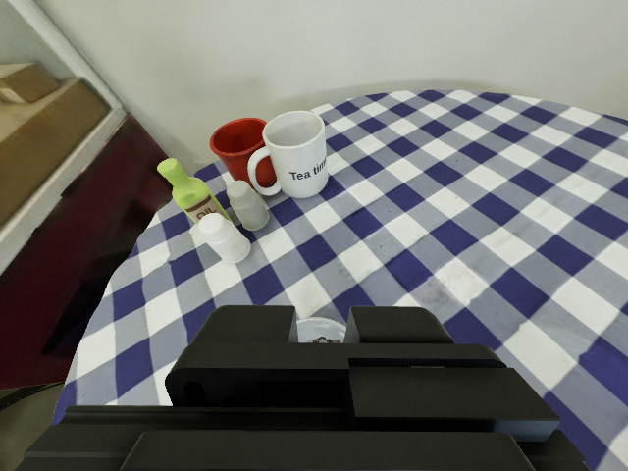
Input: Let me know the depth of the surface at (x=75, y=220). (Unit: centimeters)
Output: Approximately 46.6 cm
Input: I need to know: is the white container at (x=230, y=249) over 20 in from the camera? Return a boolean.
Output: False
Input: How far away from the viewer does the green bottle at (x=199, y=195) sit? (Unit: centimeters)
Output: Approximately 24.6 cm
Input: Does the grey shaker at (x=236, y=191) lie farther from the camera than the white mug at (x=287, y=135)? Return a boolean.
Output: False
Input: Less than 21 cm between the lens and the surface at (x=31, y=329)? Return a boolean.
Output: False
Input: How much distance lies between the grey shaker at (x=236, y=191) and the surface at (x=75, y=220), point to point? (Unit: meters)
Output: Approximately 0.493 m
